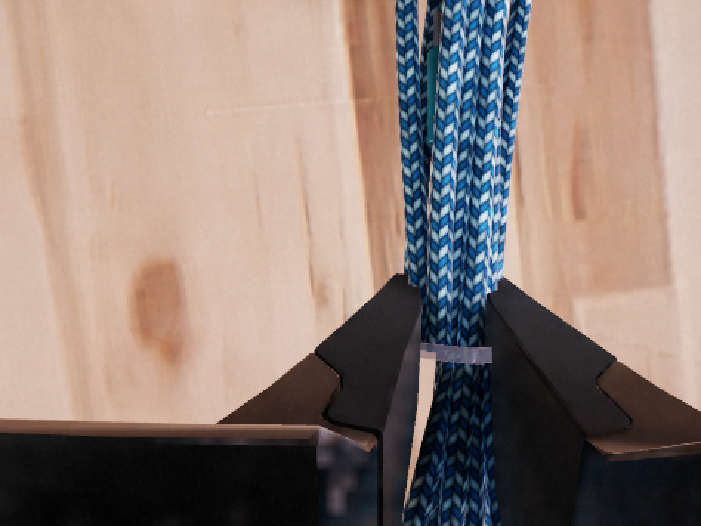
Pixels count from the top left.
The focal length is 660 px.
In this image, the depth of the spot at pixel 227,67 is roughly 19.6 cm.
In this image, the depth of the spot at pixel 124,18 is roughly 19.8 cm.
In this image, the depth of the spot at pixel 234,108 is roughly 19.6 cm.
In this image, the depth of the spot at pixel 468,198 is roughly 9.9 cm.
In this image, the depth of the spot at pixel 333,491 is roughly 4.1 cm.
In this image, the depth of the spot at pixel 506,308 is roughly 9.1 cm.
